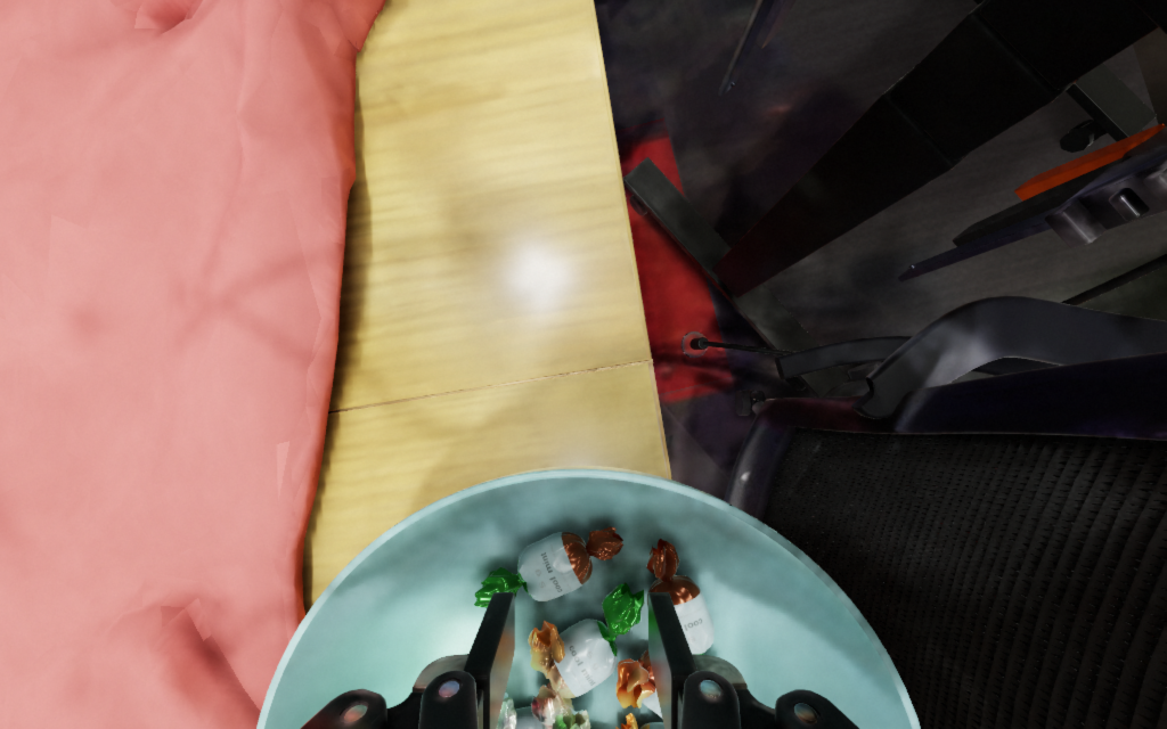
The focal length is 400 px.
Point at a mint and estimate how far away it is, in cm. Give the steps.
Location: (549, 558)
Edge pixels: (474, 603), (619, 535)
Size in pixels = √((619 - 474)² + (603 - 535)²) = 160 px
True size ≈ 6.2 cm
Distance from the camera = focal length × true size / size in pixels = 400 × 6.2 / 160 = 15.5 cm
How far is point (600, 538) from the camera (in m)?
0.155
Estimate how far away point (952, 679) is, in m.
0.232
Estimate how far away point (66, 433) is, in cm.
17.0
